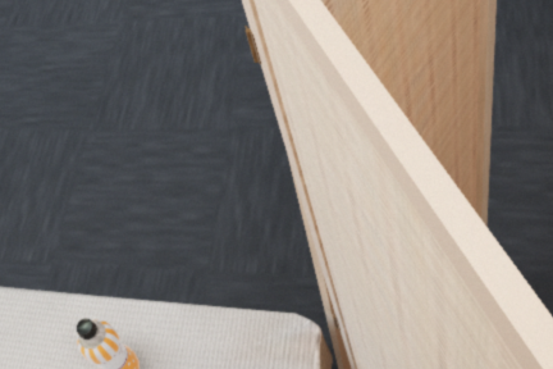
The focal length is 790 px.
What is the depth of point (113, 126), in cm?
271.8
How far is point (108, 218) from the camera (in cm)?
249.8
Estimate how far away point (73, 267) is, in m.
2.425
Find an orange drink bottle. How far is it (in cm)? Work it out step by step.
Position in the image: (113, 360)
Edge pixels: (97, 366), (121, 342)
Size in the image = sqrt((121 - 97)^2 + (366 - 342)^2) = 34 px
Real size: about 5.5 cm
Depth = focal length * real size / size in the image = 790 * 5.5 / 34 = 127.8 cm
